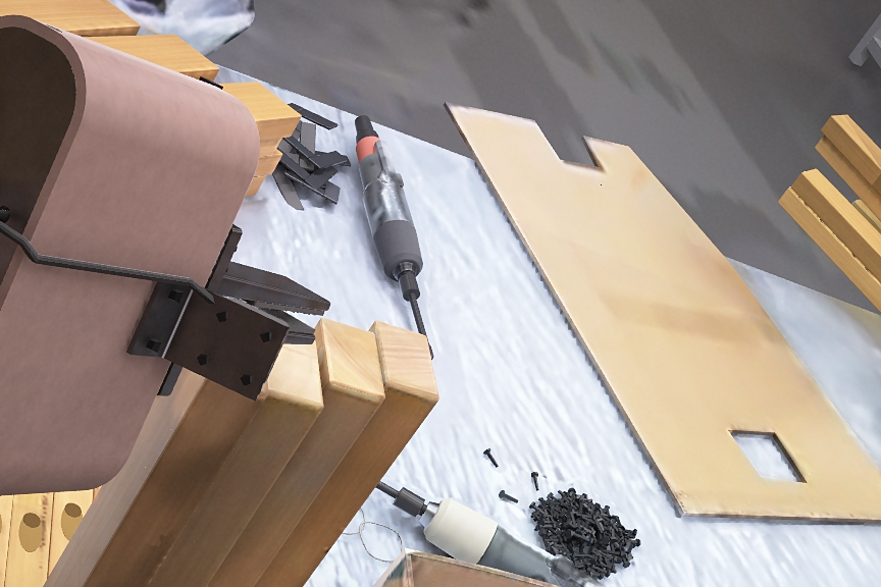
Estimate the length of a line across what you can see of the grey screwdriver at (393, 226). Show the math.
Physical size ≈ 4.3 cm
Edge pixels: (371, 232), (412, 221)
Size in pixels = √((412 − 371)² + (232 − 221)²) = 42 px
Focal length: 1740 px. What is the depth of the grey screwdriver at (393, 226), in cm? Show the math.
Depth = focal length × physical size / size in pixels = 1740 × 4.3 / 42 = 178.1 cm
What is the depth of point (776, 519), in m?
1.728
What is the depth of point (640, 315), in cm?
188.2
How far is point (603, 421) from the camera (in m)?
1.708
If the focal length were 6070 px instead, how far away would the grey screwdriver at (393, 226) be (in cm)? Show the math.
Depth = focal length × physical size / size in pixels = 6070 × 4.3 / 42 = 621.5 cm
